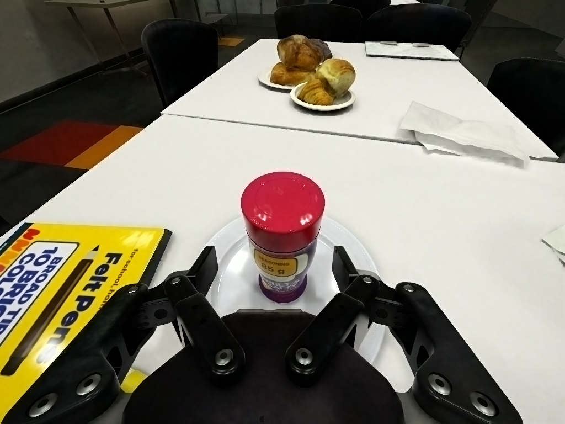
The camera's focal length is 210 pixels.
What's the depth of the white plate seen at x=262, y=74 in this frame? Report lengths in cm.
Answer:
58.6
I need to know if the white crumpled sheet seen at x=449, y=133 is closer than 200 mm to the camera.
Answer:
No.
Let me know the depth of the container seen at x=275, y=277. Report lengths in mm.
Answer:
150
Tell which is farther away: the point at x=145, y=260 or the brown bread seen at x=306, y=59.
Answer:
brown bread seen at x=306, y=59
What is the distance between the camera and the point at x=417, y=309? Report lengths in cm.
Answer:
9.1
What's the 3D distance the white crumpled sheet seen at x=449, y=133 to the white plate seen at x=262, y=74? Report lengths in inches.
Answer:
18.8
